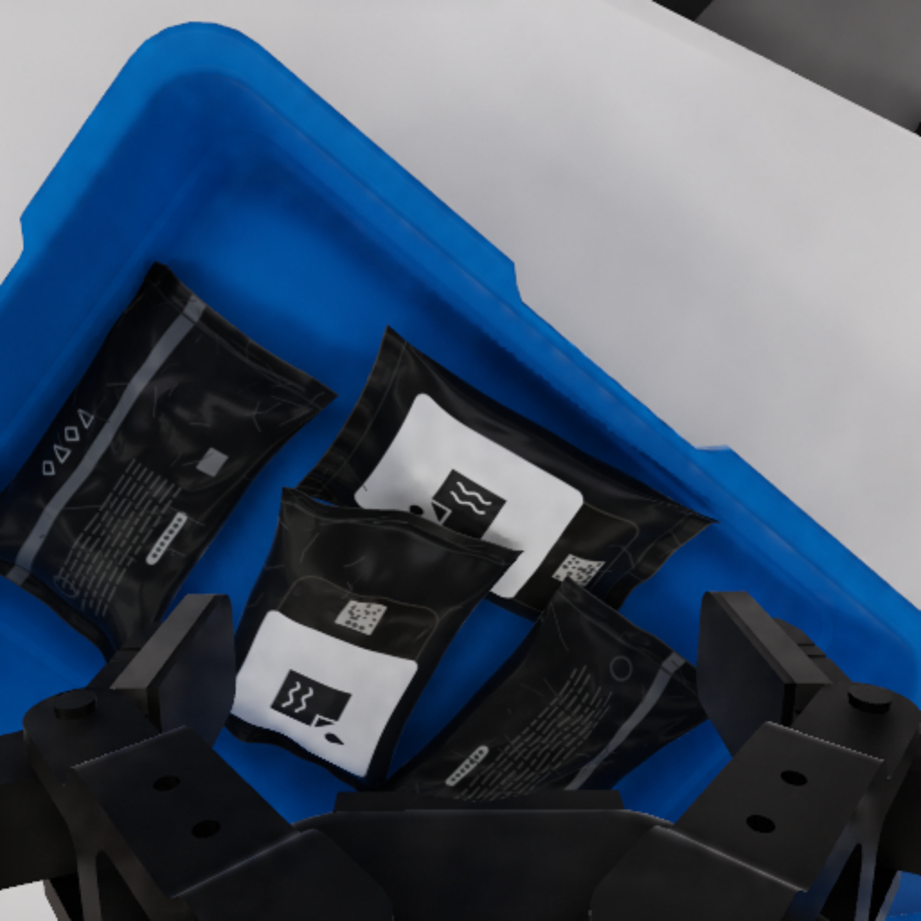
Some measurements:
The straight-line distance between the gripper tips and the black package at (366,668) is 15.5 centimetres.
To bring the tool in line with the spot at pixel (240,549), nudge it left.
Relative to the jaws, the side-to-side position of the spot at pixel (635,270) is 6.8 centimetres to the right.
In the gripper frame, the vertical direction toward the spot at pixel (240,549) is down.
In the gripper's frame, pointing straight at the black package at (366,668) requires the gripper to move down.
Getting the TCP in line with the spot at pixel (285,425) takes 6.3 centimetres to the left and 1.3 centimetres up.
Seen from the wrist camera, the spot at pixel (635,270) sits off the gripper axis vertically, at 6.7 centimetres up.
